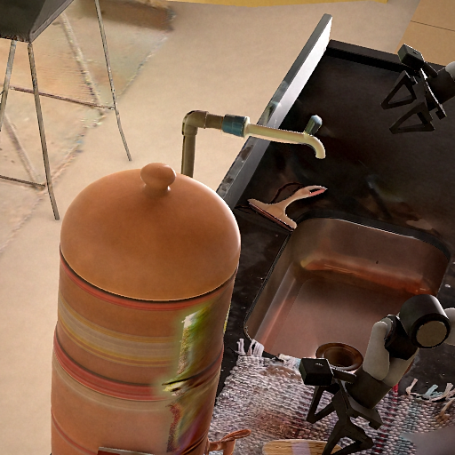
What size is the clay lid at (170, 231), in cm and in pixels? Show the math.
Real size ≈ 22.8 cm
Opposite edges: (60, 231), (239, 231)
Size in the image = 239 − 60 = 179 px
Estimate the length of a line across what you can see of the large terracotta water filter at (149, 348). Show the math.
Real size ≈ 22.5 cm
Opposite edges: (53, 348), (223, 348)
Size in the image = 223 − 53 = 170 px
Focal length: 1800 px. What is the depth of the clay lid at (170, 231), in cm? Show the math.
Depth = focal length × real size / size in the image = 1800 × 22.8 / 179 = 229.3 cm
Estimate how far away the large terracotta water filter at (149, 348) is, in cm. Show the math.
Depth = focal length × real size / size in the image = 1800 × 22.5 / 170 = 238.2 cm
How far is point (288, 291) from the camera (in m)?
3.369
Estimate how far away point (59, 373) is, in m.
2.382
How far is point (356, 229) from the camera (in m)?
3.406
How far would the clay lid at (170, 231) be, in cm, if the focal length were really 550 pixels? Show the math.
Depth = focal length × real size / size in the image = 550 × 22.8 / 179 = 70.1 cm
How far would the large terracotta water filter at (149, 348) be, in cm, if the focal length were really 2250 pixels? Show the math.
Depth = focal length × real size / size in the image = 2250 × 22.5 / 170 = 297.8 cm
